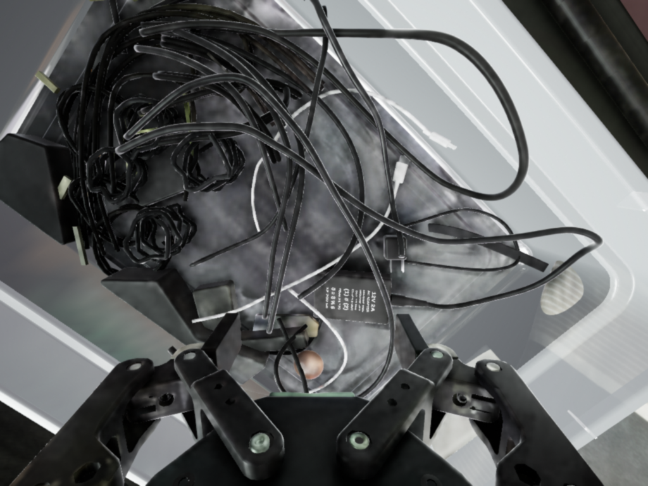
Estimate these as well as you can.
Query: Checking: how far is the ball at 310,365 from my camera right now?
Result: 12.8 in
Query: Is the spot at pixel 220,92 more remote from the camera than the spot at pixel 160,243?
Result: No
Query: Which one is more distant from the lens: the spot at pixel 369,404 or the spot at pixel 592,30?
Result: The spot at pixel 592,30
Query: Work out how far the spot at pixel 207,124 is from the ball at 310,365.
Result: 9.9 in
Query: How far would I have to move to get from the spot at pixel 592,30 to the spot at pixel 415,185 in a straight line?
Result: 7.9 in
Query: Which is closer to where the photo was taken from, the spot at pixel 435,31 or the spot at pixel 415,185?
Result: The spot at pixel 435,31
